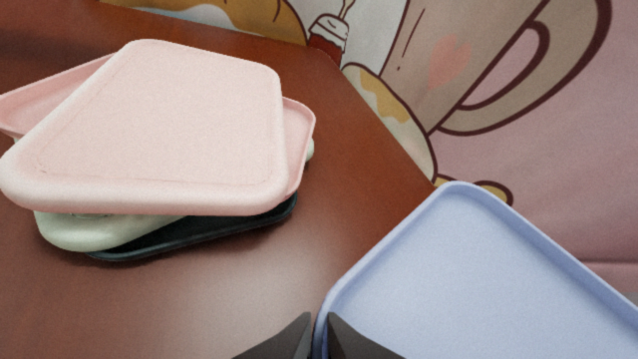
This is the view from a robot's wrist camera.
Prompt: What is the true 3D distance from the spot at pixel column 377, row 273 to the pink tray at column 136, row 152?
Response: 17.1 cm

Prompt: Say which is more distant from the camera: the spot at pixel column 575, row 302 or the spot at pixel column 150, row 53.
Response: the spot at pixel column 150, row 53

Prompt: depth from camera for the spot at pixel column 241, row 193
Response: 14.4 cm

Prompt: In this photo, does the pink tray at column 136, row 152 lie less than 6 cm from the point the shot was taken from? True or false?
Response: false

